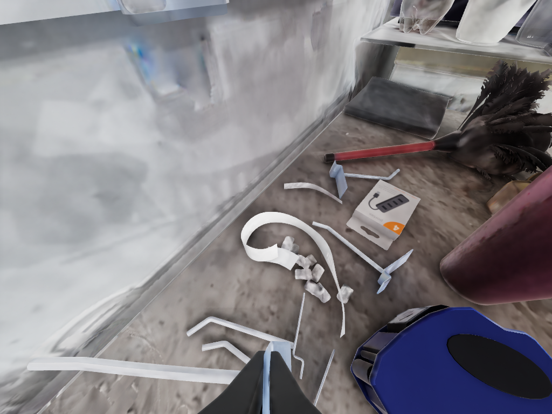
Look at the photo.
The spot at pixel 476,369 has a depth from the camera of 12.3 centimeters.
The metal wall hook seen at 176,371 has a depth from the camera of 8.2 centimeters.
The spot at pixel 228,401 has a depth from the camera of 3.9 centimeters.
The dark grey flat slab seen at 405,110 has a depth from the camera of 42.2 centimeters.
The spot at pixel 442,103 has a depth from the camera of 42.8 centimeters.
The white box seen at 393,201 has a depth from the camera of 26.5 centimeters.
